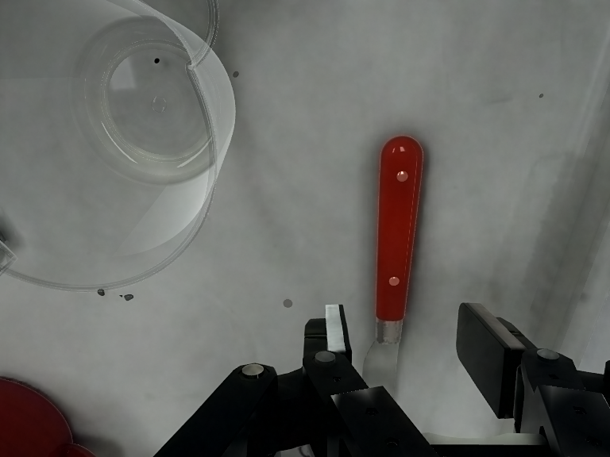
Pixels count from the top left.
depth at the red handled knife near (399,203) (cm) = 19.4
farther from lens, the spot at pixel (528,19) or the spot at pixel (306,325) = spot at pixel (528,19)
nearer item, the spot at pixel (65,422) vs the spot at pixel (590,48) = spot at pixel (590,48)
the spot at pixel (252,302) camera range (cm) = 22.5
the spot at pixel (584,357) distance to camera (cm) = 23.9
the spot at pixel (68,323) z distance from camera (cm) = 23.1
